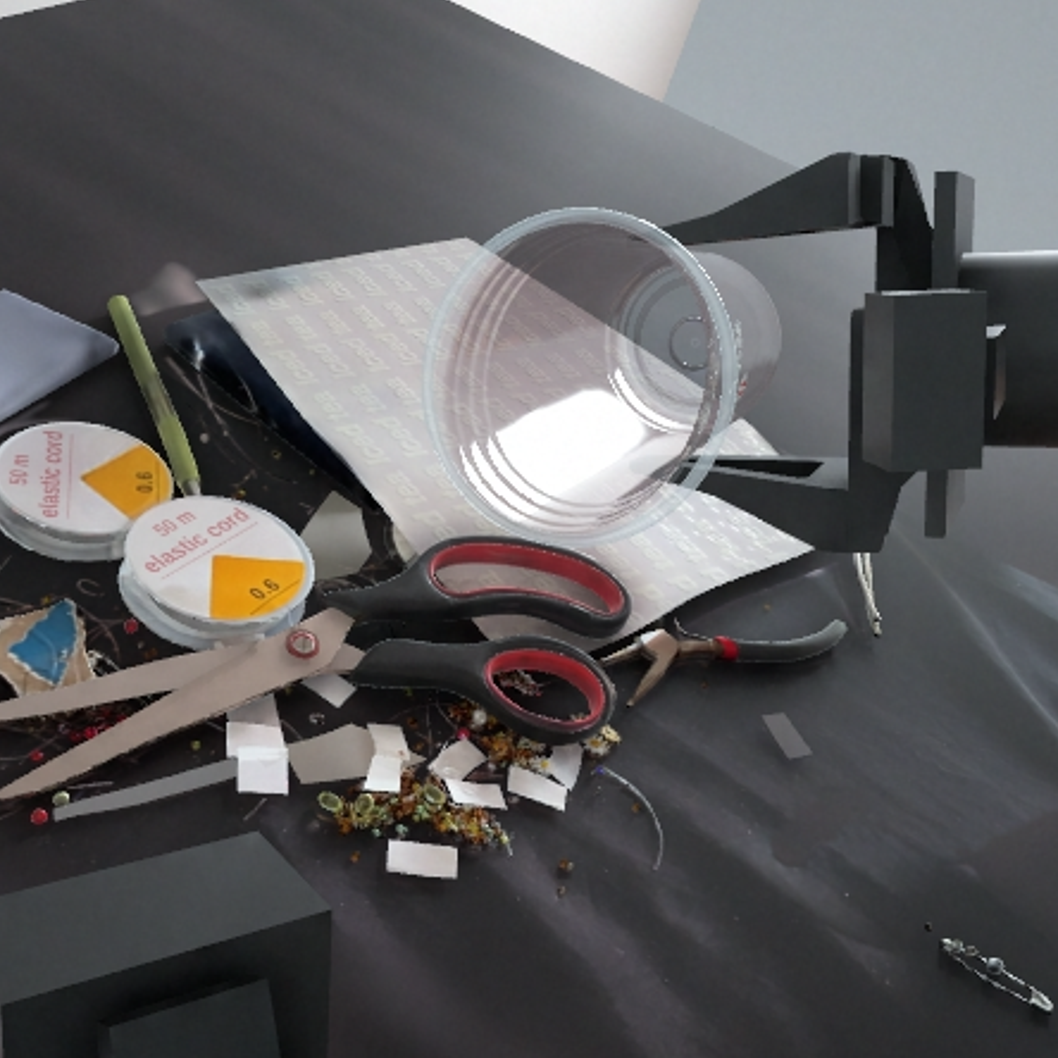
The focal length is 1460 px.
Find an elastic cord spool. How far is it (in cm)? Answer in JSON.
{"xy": [203, 544], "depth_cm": 50.0}
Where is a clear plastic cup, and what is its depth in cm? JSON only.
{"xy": [520, 411], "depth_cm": 44.7}
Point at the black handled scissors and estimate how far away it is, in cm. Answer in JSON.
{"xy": [239, 677], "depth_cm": 46.3}
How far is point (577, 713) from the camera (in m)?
0.509
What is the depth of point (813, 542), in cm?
43.6
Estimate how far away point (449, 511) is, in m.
0.556
